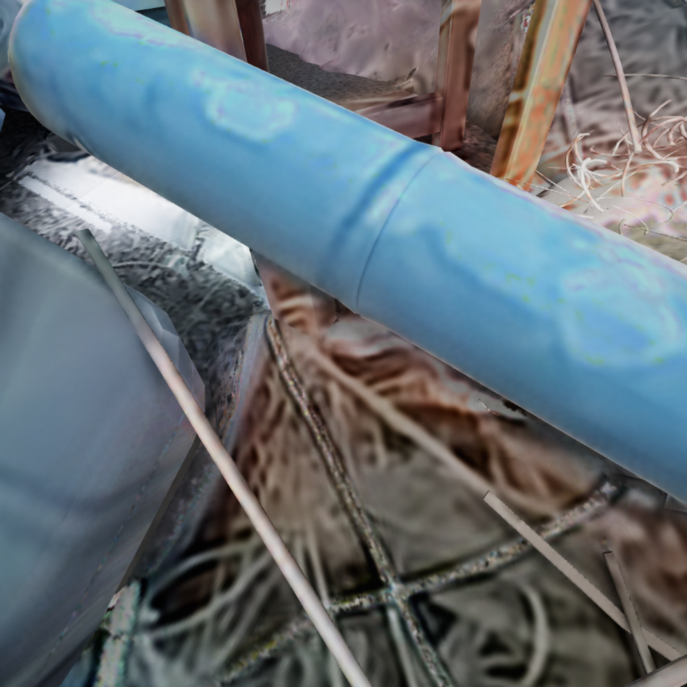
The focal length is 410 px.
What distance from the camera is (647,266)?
0.131 m

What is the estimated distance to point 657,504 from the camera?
0.191 metres

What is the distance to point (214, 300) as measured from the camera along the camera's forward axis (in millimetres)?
345

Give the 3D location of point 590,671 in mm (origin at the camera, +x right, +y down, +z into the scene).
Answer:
(100, 133, 168)

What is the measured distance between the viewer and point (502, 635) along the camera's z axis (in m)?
0.177

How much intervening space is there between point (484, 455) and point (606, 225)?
18.2 centimetres

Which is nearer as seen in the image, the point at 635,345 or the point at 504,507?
the point at 635,345

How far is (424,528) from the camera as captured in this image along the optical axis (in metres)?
0.197

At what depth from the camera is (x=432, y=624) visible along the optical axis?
0.617 ft

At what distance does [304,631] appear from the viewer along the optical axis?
0.208 meters

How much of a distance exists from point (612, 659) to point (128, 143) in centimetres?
29.6

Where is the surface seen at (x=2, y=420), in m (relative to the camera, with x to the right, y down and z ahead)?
(-0.111, 0.025, 0.135)

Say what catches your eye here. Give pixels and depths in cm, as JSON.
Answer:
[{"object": "long blue pipe", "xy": [603, 349], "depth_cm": 12.7}]

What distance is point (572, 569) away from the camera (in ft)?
0.572

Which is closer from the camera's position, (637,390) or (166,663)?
(637,390)

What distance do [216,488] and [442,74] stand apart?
1.344 ft

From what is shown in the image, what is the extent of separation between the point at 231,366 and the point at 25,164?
439mm

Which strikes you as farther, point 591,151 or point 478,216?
point 591,151
